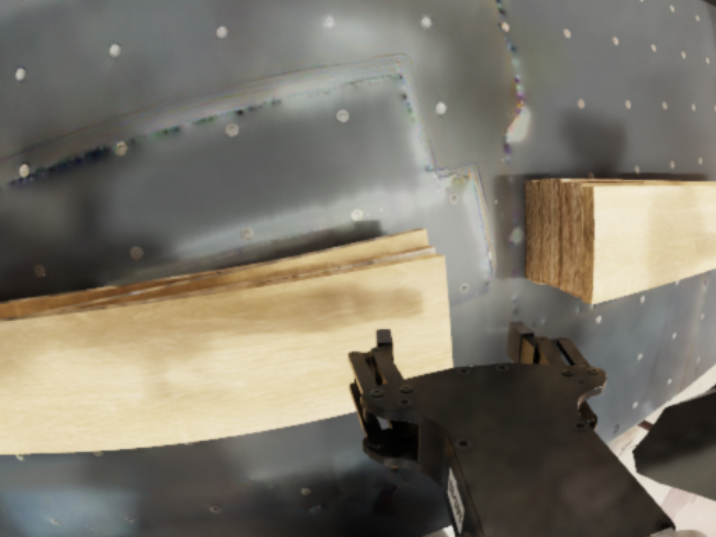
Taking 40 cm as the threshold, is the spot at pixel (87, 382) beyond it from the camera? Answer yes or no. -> no
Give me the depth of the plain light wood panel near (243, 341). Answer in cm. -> That's 23.2 cm.
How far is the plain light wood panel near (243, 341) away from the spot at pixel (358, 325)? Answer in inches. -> 2.6 in or so.
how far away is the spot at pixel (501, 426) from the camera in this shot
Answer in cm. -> It's about 11.4 cm away.
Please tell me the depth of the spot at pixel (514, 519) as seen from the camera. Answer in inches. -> Around 3.0 in.
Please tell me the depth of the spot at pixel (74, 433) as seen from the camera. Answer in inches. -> 8.3 in, roughly.
